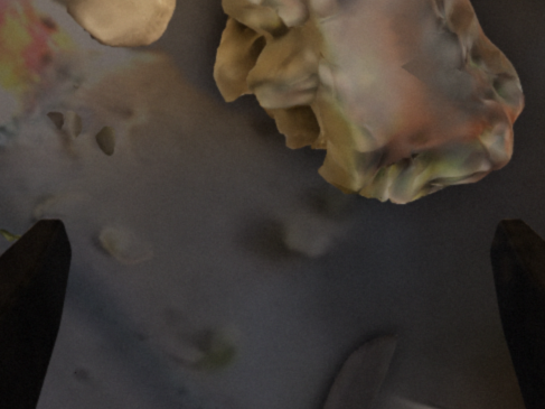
<question>depth of the spot at (496, 105)
[A] 0.16 meters [B] 0.10 meters [C] 0.07 meters</question>
<answer>[A]</answer>
<question>Could you figure out which of the spot at (520, 343) and the spot at (379, 118) is farther away?
[A] the spot at (520, 343) [B] the spot at (379, 118)</question>
<answer>[B]</answer>
<question>Guess how far the spot at (261, 89) is from the lens.
[A] 0.53 meters [B] 0.35 meters [C] 0.23 meters [D] 0.15 meters</question>
<answer>[D]</answer>
<question>Depth estimate for the spot at (378, 100), please.
[A] 0.05 meters [B] 0.03 meters [C] 0.15 meters [D] 0.09 meters</question>
<answer>[C]</answer>
